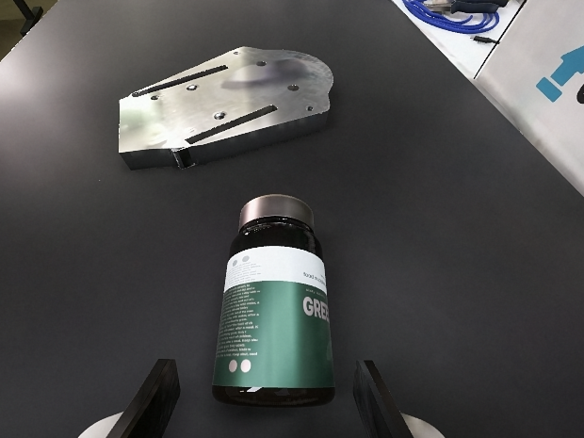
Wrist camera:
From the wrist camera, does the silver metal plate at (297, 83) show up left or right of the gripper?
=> right
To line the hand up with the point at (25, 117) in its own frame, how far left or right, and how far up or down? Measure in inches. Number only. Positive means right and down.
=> [-12, -6]
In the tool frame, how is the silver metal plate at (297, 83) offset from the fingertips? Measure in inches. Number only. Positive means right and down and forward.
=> [+1, -8, +9]
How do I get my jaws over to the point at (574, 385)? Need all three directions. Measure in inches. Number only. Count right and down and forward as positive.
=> [+8, +2, +1]
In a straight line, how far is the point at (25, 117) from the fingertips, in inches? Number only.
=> 16
